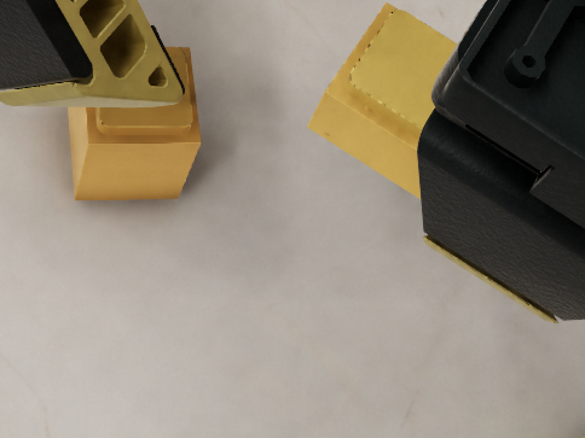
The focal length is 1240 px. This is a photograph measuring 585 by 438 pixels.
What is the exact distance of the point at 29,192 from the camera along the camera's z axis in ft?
1.234

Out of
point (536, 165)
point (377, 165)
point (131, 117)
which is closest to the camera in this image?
point (536, 165)

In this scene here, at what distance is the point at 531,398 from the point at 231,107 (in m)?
0.134

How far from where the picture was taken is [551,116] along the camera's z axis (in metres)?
0.208

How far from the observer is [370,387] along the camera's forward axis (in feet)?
1.241

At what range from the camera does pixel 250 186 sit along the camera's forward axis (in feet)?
1.299

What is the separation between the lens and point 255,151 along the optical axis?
40.2cm

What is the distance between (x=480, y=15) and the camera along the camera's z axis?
0.226 meters

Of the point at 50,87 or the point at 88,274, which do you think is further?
the point at 88,274

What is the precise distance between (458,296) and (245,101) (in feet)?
0.309

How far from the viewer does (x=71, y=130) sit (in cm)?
38.1

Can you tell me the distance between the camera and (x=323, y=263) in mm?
391

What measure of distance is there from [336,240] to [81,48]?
15.6cm

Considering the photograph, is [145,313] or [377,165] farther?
[145,313]

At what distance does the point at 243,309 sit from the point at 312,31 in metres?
0.106

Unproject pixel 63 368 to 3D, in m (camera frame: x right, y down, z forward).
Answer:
(-0.065, 0.043, 0.357)

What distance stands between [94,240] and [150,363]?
41mm

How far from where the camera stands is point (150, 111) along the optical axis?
13.70 inches

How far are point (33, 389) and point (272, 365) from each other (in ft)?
0.230

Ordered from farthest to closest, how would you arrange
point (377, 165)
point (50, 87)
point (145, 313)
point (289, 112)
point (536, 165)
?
1. point (289, 112)
2. point (145, 313)
3. point (377, 165)
4. point (50, 87)
5. point (536, 165)

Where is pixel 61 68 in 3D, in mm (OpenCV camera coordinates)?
(-48, -31, 257)

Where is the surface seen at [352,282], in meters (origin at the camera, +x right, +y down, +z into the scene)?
(0.019, 0.020, 0.391)

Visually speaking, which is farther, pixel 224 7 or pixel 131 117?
pixel 224 7
